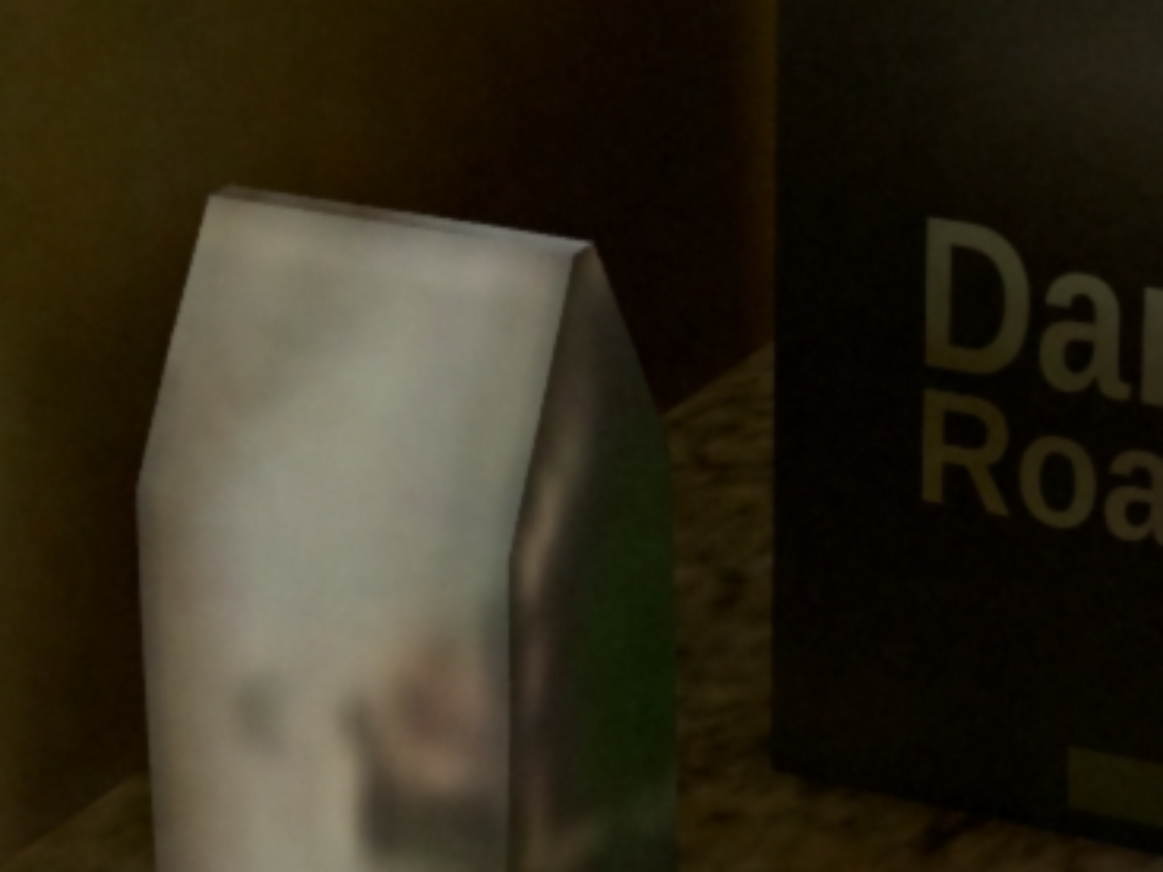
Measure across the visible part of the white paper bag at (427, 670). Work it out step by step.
Real span: about 8.6 cm
Opposite edges: (145, 674), (675, 667)
Span in pixels = sqrt((675 - 145)^2 + (674 - 667)^2) = 530 px
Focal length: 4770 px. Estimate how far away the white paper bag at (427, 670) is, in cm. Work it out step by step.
Depth = focal length * real span / span in pixels = 4770 * 8.6 / 530 = 77.4 cm
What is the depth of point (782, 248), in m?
0.85
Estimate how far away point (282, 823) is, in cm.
75.8
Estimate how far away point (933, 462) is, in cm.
85.4
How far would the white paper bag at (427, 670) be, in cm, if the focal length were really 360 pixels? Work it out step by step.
Depth = focal length * real span / span in pixels = 360 * 8.6 / 530 = 5.8 cm
